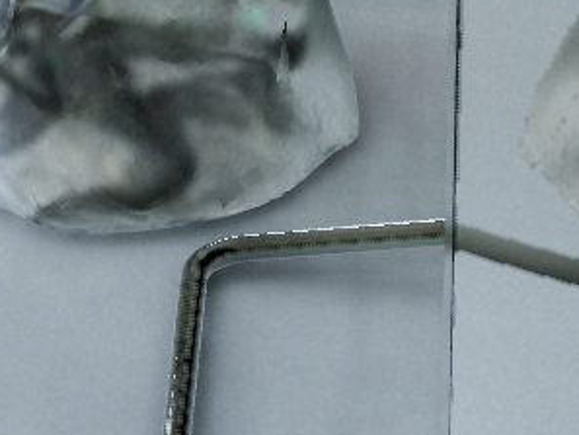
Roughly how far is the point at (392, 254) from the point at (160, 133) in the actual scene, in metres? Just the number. 0.11
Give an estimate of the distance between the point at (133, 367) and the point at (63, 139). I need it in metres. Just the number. 0.11
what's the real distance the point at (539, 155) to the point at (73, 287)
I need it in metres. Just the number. 0.49
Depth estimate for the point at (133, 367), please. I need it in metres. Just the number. 1.48
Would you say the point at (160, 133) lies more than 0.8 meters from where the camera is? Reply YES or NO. YES
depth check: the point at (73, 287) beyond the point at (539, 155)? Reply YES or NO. YES
